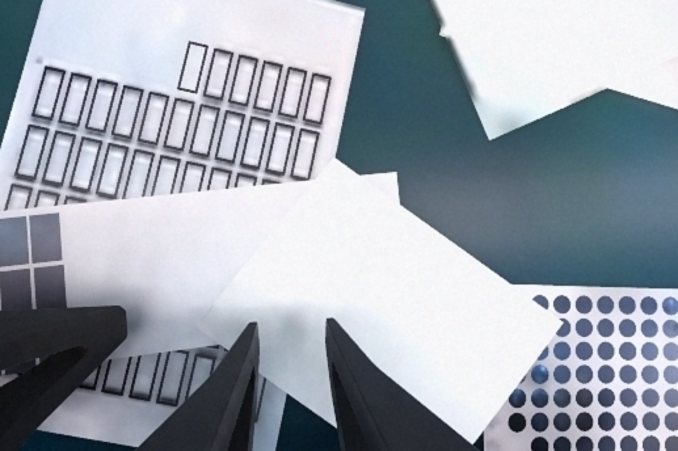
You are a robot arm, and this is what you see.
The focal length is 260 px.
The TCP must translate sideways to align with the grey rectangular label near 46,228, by 120mm to the left.
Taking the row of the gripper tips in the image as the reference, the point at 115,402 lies below it.
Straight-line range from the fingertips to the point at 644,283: 202mm.
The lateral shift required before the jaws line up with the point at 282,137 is 2mm to the left.
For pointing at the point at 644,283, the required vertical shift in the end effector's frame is down.
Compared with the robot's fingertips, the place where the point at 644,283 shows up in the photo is higher.
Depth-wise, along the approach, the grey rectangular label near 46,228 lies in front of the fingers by 47mm.
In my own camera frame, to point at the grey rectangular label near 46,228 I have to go up.
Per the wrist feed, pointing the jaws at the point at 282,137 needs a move up.
